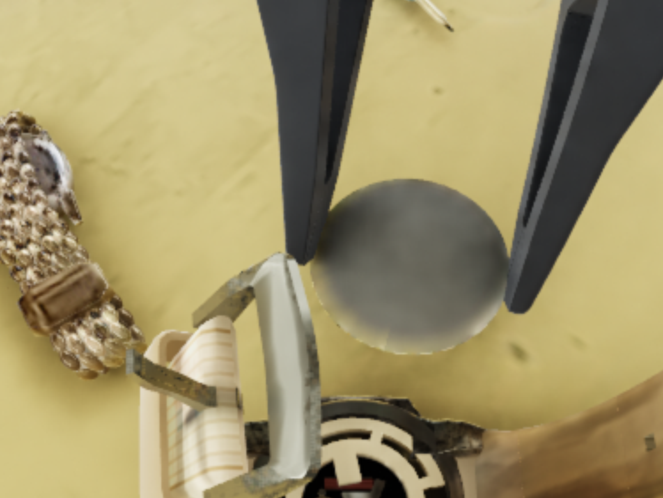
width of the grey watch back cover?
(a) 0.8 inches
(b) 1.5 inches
(b)
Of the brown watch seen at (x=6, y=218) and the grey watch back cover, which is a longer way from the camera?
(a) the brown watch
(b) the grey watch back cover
(a)
